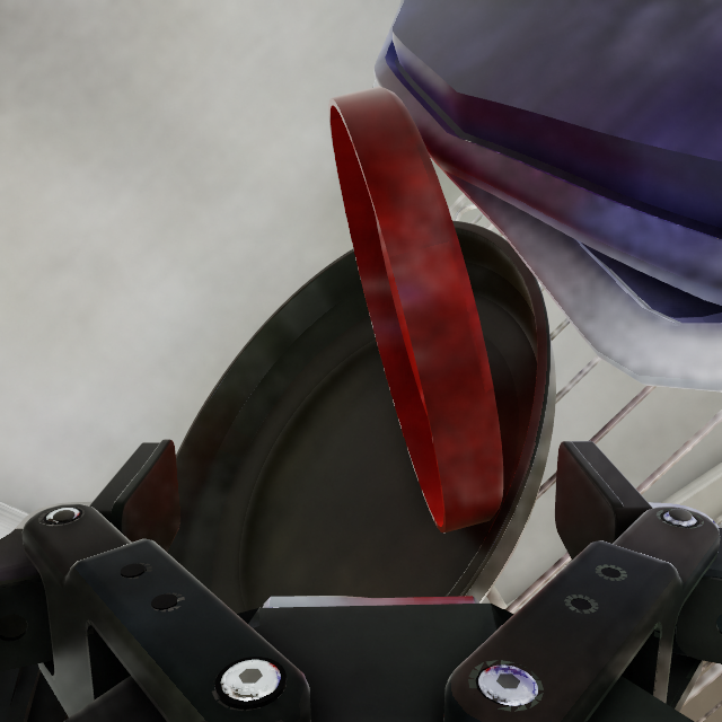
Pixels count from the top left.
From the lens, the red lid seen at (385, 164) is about 195 millimeters away.
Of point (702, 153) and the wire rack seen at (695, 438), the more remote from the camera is the wire rack seen at (695, 438).
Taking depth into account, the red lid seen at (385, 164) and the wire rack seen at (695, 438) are 144 millimeters apart.
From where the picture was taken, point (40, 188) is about 561 millimeters away.
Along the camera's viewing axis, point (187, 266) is 619 millimeters out.
